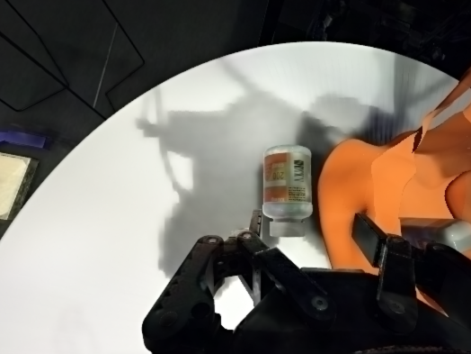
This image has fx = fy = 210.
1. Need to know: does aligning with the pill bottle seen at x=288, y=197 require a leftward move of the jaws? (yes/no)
yes
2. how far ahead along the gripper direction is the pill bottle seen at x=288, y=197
approximately 1.8 inches
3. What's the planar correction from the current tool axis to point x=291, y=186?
left by 0.3 inches, then up by 0.4 inches
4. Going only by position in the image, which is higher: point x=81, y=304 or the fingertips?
the fingertips
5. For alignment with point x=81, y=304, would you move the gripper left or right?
left
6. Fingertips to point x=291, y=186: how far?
approximately 2.1 inches
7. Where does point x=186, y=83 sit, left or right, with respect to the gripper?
left
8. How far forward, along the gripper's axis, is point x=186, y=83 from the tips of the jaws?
approximately 5.3 inches
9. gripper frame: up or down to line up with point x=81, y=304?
down
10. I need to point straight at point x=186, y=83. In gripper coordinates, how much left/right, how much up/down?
left by 5.3 inches, then up by 4.7 inches
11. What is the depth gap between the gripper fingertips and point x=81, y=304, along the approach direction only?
approximately 0.4 inches
